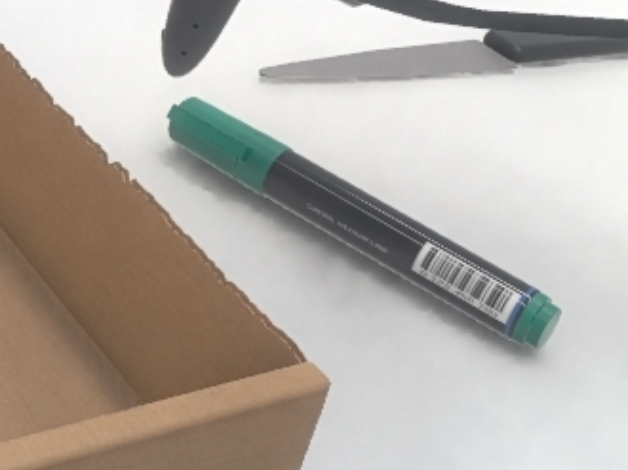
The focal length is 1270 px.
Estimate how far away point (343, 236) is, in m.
0.38
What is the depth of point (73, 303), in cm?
32.2
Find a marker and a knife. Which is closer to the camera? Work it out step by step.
Marker: at (524, 309), depth ≈ 35.2 cm
Knife: at (469, 54), depth ≈ 54.7 cm
Comparison: 35.2 < 54.7
Answer: marker
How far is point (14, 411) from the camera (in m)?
0.29
